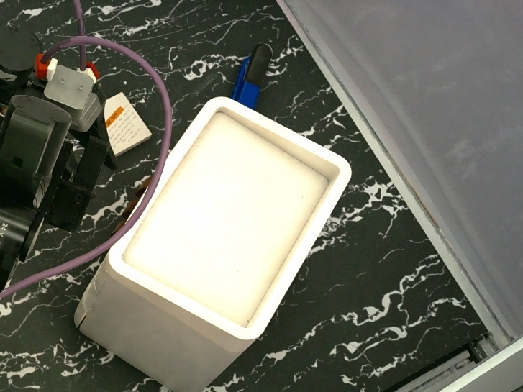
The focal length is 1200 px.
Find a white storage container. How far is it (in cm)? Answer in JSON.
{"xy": [280, 183], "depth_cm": 145.8}
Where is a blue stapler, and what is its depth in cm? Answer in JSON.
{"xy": [250, 73], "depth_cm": 172.8}
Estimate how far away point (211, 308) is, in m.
1.379
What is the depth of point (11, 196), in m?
1.069
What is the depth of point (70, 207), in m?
1.222
